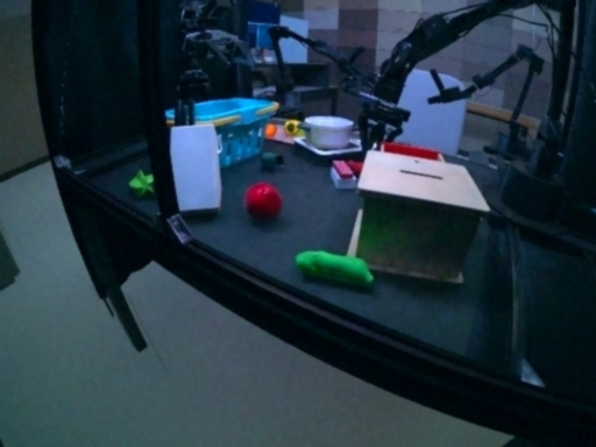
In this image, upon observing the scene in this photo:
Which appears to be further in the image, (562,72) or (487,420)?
(562,72)

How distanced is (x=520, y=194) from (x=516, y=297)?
0.250 m

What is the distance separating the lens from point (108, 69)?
0.702m

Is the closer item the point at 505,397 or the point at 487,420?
the point at 505,397

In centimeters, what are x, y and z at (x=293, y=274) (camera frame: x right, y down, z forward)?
(-0.5, 6.0, 35.8)

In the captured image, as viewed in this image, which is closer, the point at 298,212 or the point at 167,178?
the point at 167,178

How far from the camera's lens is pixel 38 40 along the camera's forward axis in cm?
47.1

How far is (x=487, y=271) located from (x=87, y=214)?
952mm

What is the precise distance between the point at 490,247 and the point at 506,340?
0.199 meters

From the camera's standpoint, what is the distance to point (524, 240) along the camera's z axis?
1.412 ft

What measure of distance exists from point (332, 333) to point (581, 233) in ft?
1.717

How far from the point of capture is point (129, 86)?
0.808 m

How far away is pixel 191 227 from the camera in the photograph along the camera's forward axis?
1.448 feet

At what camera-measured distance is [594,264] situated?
0.332 meters

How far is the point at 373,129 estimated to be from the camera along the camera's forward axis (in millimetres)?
536

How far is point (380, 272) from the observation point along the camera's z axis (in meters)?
0.352

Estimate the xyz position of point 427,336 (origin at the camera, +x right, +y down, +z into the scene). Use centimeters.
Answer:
(13.1, 11.5, 27.3)

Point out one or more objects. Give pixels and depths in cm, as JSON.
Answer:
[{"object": "green toy", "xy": [142, 187], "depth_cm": 50.6}, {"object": "blue basket", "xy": [255, 112], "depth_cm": 61.5}, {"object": "long green vegetable", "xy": [318, 263], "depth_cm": 33.7}, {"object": "wooden drawer box", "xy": [435, 221], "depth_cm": 30.8}]
